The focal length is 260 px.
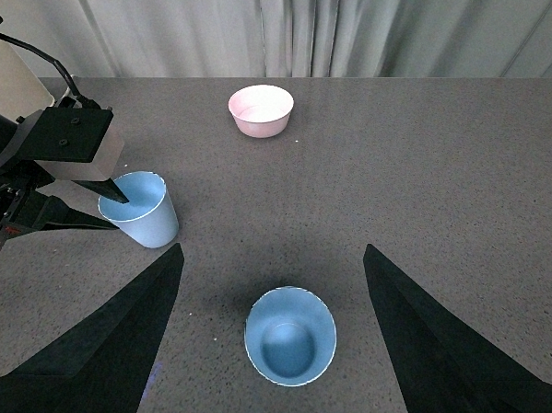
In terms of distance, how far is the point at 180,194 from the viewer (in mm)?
430

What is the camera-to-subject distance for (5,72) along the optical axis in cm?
45.9

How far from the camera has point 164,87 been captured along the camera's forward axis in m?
0.627

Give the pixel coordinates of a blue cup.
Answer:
(297, 323)

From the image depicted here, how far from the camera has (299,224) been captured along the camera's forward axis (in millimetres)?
391

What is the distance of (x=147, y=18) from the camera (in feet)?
1.894

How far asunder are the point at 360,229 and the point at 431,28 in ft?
1.766

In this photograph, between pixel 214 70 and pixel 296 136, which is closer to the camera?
pixel 296 136

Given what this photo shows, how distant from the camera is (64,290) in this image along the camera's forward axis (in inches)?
13.30

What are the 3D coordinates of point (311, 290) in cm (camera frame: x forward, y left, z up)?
(33.2, -4.4, -10.5)

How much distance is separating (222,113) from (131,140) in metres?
0.187

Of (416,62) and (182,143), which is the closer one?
(182,143)

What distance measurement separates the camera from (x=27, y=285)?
34.2cm

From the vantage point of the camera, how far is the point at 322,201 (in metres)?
0.416

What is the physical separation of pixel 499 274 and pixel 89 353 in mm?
435

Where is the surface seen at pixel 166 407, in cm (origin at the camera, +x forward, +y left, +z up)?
(26.4, 11.0, -20.2)

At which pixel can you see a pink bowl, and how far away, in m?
(266,103), 0.556 m

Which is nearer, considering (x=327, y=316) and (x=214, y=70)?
(x=327, y=316)

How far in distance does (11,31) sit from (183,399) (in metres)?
0.871
